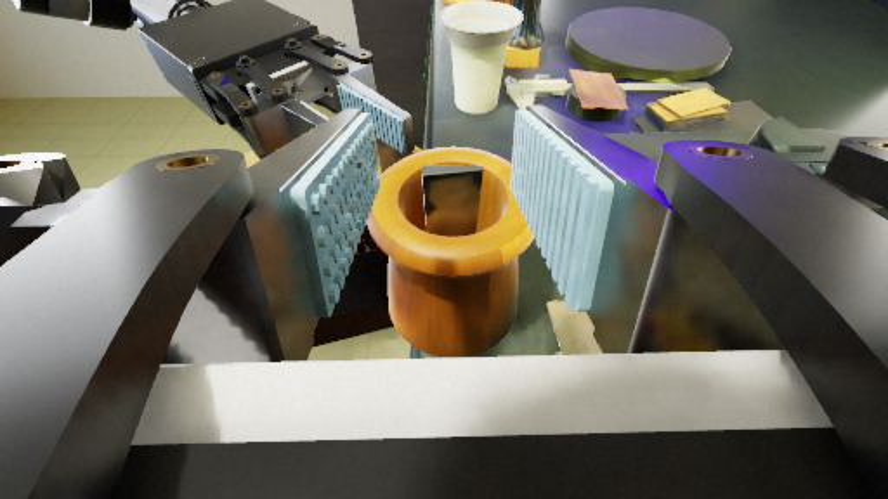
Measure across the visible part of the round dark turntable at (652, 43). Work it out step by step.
Real size ≈ 19.2 cm
Edge pixels: (565, 39), (729, 48)
Size in pixels = √((729 - 565)² + (48 - 39)²) = 164 px
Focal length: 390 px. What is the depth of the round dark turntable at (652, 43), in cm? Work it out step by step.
Distance = focal length · real size / size in pixels = 390 · 19.2 / 164 = 45.7 cm
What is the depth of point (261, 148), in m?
0.236
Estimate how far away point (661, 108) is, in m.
0.399
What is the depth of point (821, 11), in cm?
59.5
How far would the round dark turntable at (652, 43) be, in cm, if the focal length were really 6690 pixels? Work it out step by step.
Distance = focal length · real size / size in pixels = 6690 · 19.2 / 164 = 783.2 cm
